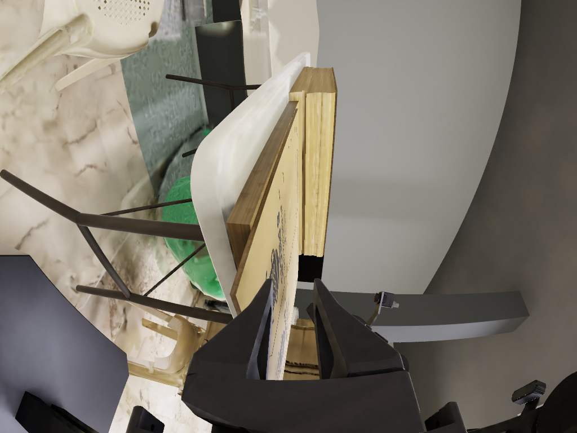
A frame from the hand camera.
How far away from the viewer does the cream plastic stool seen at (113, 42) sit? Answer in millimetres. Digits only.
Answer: 327
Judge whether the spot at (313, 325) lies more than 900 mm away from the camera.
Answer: yes
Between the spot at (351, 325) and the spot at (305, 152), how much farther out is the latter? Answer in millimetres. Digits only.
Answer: 509
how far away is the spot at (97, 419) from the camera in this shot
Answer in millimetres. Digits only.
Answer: 452
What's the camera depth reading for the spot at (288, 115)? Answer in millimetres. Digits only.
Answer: 432
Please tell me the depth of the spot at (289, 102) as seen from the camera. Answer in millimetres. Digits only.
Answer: 508
